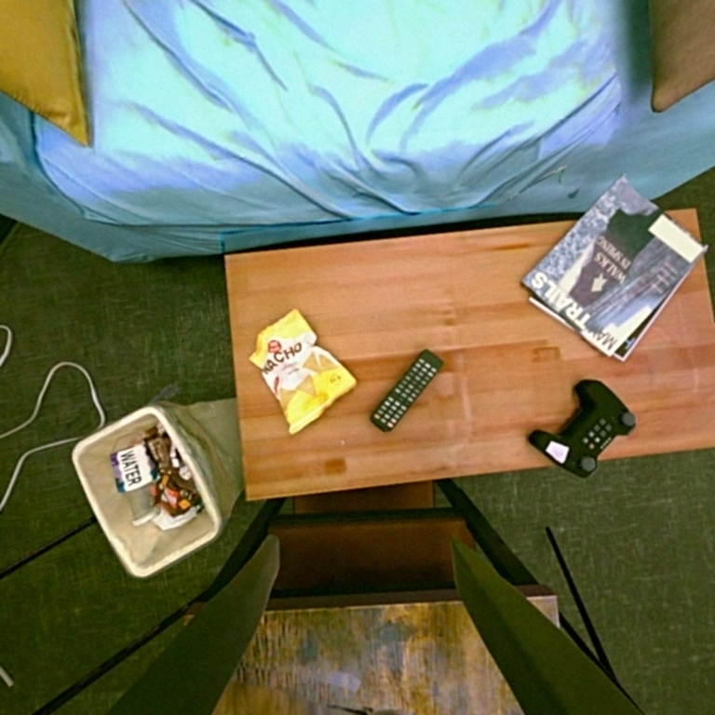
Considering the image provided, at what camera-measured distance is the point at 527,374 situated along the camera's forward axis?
0.397 m

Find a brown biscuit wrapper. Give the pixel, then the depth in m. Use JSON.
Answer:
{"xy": [178, 504], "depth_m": 0.499}

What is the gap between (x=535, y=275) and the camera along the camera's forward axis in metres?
0.393

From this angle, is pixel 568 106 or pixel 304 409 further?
pixel 568 106

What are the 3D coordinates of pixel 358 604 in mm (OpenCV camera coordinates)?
(2, 331, 287)

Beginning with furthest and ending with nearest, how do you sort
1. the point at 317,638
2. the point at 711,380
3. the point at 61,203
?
the point at 61,203 → the point at 711,380 → the point at 317,638

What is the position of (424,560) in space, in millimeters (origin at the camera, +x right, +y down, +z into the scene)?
(142, 433, 457)

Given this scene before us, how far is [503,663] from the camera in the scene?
0.222 feet

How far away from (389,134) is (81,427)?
4.664 feet

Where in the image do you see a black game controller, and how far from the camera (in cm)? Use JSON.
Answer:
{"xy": [571, 451], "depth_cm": 35.5}

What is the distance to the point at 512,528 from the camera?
2.772ft

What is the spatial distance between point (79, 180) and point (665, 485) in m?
2.050

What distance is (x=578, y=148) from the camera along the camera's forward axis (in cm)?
49.4

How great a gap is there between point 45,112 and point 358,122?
0.540m

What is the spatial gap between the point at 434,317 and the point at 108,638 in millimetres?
1632

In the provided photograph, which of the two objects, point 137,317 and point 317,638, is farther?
point 137,317

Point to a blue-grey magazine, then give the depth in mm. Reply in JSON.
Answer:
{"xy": [624, 282], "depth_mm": 394}

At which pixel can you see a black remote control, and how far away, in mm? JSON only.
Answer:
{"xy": [409, 383], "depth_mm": 377}

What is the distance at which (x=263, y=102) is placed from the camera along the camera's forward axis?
42.0 centimetres

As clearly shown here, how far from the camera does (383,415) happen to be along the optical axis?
1.228 feet

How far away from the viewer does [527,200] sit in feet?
2.083

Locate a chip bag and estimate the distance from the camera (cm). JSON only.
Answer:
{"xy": [309, 392], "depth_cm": 37.2}
